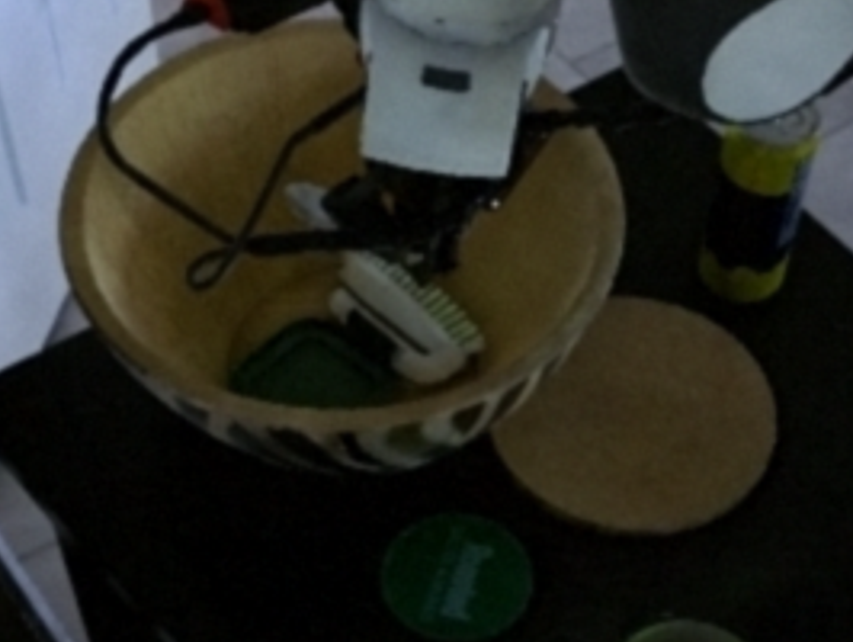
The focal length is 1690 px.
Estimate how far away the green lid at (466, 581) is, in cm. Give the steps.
Real size ~ 8.8 cm
Opposite edges: (378, 581), (531, 581)
Apparent size = 531 - 378 = 153 px
Depth = focal length * real size / apparent size = 1690 * 8.8 / 153 = 97.2 cm
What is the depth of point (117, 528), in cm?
98.8
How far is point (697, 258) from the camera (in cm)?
114.5
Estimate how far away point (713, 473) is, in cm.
103.1
